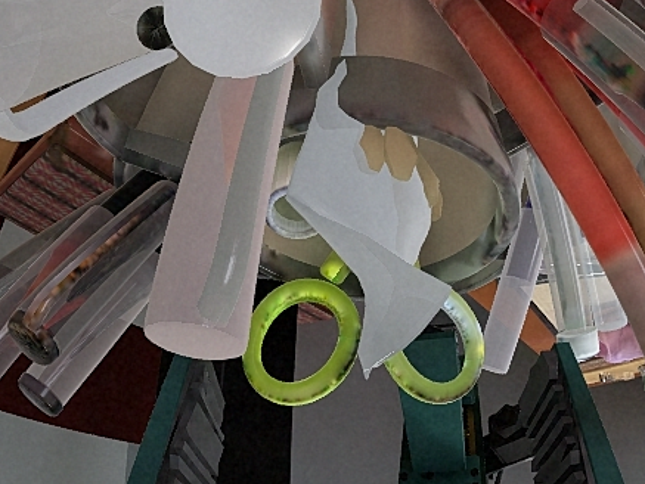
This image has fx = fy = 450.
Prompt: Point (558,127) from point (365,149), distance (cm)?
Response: 3.8 cm.

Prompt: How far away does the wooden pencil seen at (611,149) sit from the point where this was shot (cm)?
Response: 6.9 cm.

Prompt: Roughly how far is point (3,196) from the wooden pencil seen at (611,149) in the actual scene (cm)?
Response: 111.2 cm.

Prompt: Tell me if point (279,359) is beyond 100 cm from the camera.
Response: No.

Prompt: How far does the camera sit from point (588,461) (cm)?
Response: 7.0 cm.

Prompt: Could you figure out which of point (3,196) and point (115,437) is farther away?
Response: Point (115,437).

